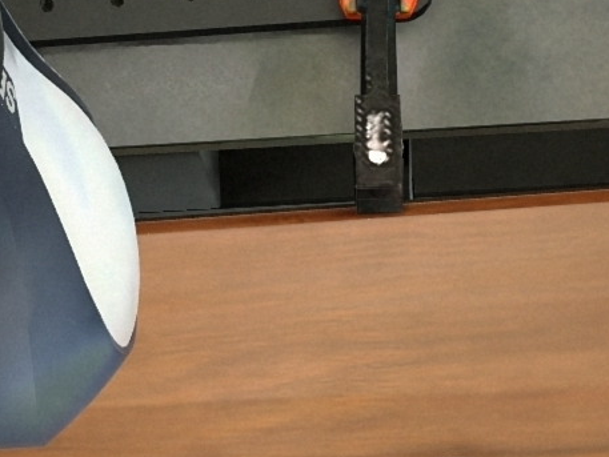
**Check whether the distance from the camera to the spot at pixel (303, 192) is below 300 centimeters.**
yes

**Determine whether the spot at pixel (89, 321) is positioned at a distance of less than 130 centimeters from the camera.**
yes

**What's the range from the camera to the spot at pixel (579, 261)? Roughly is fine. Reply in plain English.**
Maybe 122 centimeters.

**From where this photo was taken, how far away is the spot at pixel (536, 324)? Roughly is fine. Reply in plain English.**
Depth: 122 centimeters.

